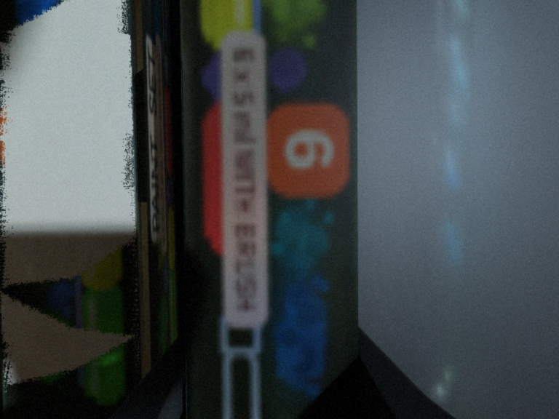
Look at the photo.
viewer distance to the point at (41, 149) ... 4.7 inches
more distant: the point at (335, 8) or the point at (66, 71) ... the point at (66, 71)
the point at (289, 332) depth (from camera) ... 3.6 inches
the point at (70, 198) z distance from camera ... 4.8 inches
